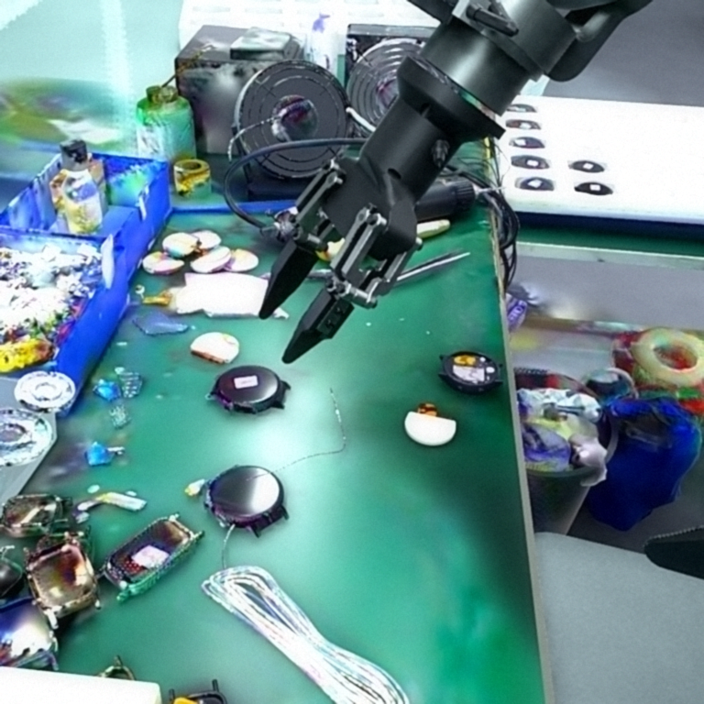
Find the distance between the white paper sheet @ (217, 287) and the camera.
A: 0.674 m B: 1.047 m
A
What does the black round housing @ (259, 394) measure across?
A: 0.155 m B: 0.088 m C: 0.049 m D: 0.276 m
C
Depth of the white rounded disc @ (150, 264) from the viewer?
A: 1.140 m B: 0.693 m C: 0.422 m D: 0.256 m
B
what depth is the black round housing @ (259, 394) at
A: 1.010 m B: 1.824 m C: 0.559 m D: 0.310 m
C
